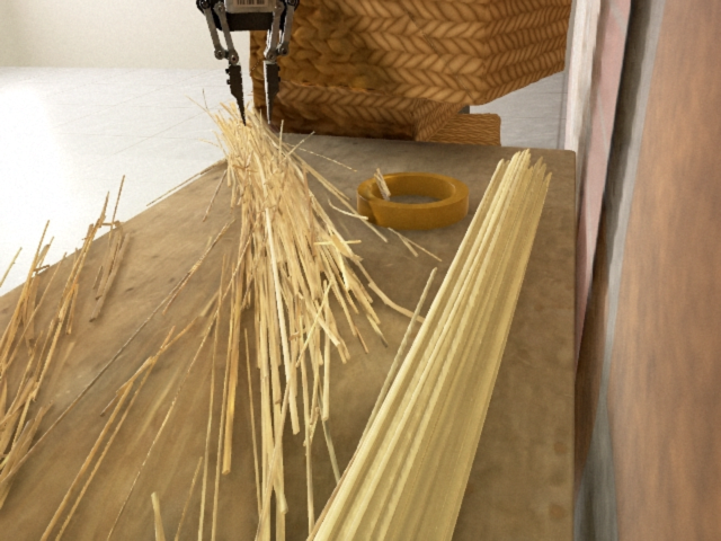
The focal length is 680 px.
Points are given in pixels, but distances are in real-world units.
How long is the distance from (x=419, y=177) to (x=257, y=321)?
0.277 m

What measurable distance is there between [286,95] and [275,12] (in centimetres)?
29.7

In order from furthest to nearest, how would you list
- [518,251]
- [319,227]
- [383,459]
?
[319,227] → [518,251] → [383,459]

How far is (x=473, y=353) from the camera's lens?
1.092 feet

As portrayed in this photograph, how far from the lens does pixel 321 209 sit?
24.70 inches

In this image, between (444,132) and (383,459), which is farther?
(444,132)

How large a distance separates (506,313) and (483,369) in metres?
0.061

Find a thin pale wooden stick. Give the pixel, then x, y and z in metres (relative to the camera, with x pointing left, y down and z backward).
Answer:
(278, 290), at (0.055, 0.013, -0.456)

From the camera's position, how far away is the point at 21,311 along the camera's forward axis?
465mm

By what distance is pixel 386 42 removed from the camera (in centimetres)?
73.7

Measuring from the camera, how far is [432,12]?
693mm

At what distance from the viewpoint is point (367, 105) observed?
86.8 centimetres

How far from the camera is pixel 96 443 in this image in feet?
1.097

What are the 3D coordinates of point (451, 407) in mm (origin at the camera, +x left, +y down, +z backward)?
(-40, 60, -298)

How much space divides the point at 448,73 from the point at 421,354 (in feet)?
1.448

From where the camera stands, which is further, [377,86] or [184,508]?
[377,86]

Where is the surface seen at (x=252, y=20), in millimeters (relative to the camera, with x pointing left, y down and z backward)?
(99, -229, -621)

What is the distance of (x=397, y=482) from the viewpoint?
0.831 feet
